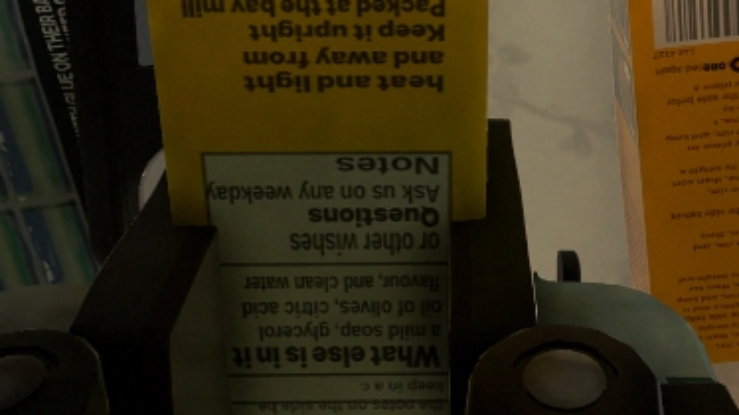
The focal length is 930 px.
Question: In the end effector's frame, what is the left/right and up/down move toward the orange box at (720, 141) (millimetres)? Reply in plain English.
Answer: The in-plane displacement from the gripper axis to the orange box at (720, 141) amounts to 73 mm to the right and 48 mm down.

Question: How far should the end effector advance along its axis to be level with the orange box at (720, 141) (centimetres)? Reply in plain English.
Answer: Projected onto the approach axis, the distance from the fingertips to the orange box at (720, 141) comes to 11.2 cm.

